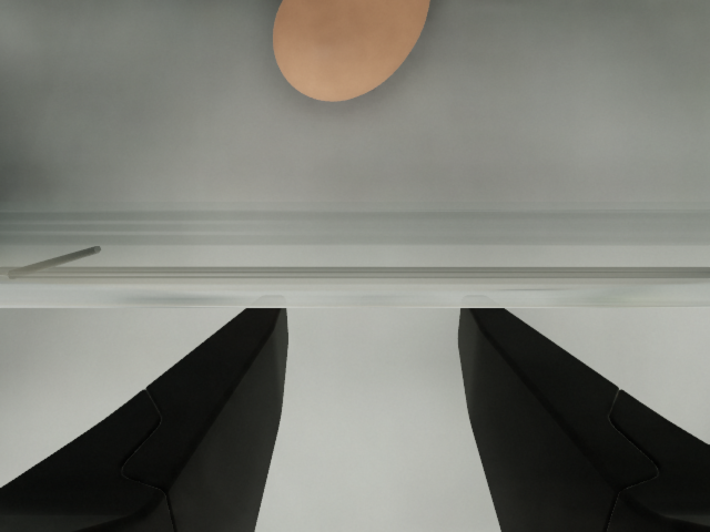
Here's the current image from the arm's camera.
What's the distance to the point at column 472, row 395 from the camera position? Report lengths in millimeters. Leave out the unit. 91
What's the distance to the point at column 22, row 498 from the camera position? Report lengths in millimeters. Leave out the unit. 49
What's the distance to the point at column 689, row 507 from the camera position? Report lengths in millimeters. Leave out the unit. 48
